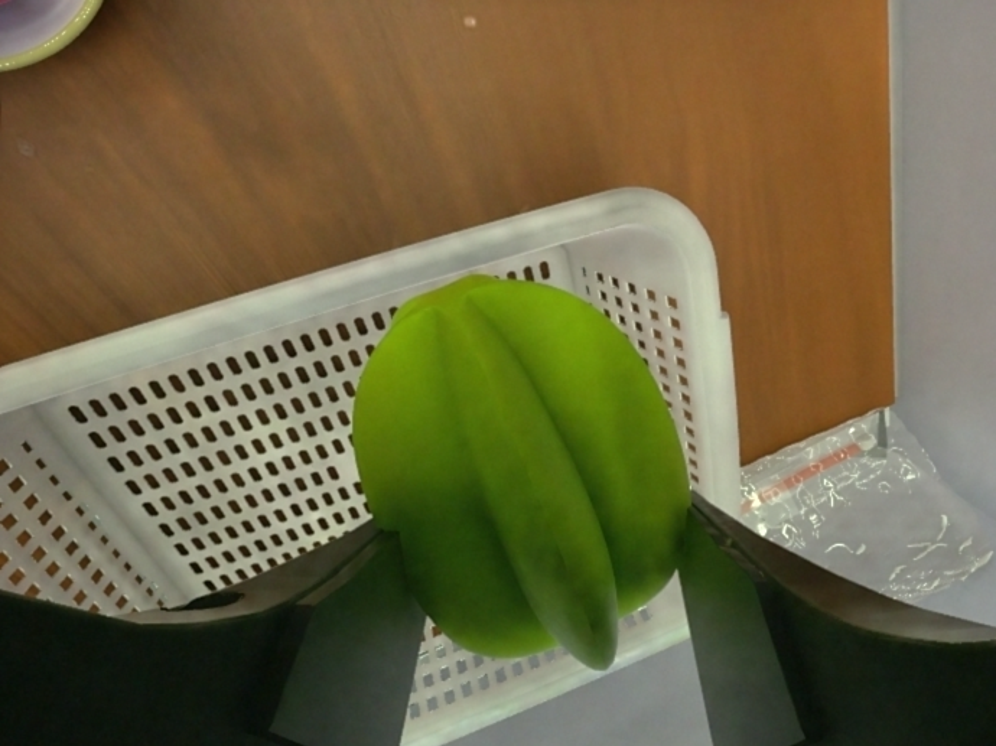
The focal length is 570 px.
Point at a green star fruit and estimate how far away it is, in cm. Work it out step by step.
Position in the image: (562, 468)
Endpoints: (448, 283), (603, 670)
Apparent span = √((603 - 448)² + (670 - 283)²) = 417 px
Physical span ≈ 8.3 cm
Distance from the camera = focal length × physical span / apparent span = 570 × 8.3 / 417 = 11.3 cm
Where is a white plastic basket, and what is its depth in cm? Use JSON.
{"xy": [661, 234], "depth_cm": 22.6}
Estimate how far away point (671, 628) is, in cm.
34.4
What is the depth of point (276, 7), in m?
0.241
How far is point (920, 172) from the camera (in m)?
0.362
